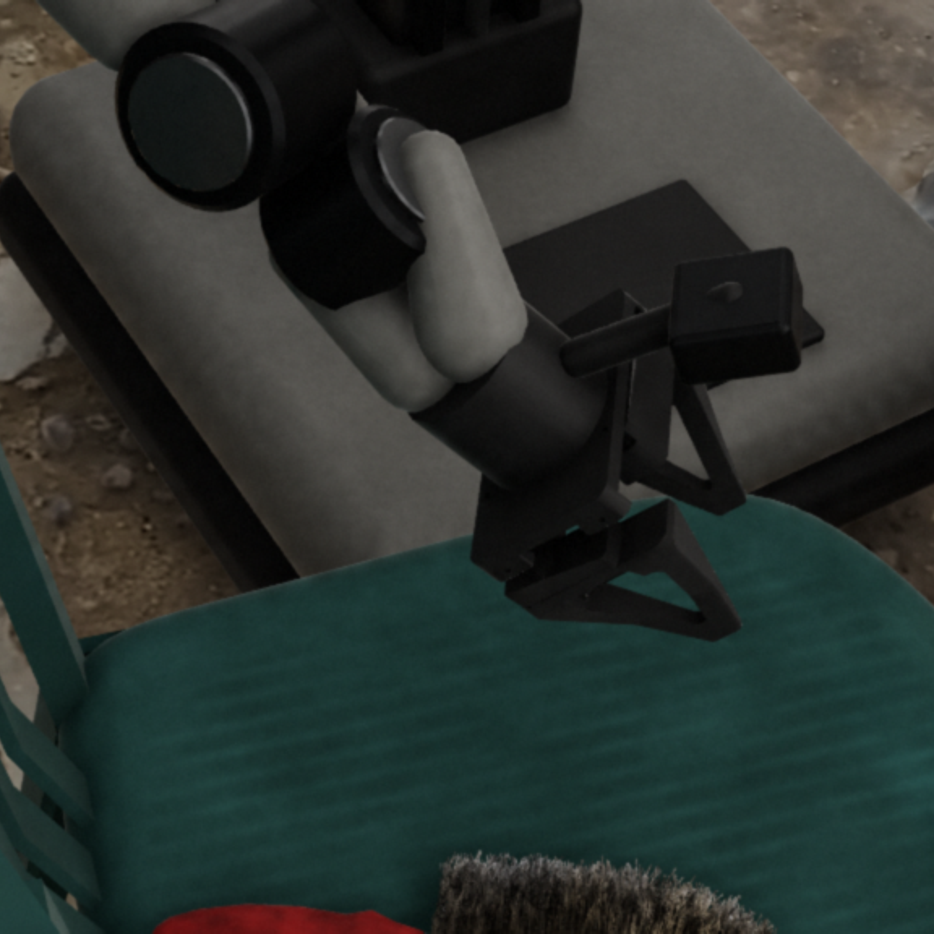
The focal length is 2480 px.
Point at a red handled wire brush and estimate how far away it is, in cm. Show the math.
Pixel: (467, 913)
Opposite edges: (439, 892), (714, 892)
Apparent size = 714 − 439 = 275 px
Real size ≈ 10.9 cm
Distance from the camera = focal length × real size / apparent size = 2480 × 10.9 / 275 = 98.3 cm
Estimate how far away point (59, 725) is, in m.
1.04
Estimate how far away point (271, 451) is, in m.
1.39
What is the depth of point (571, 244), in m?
1.49
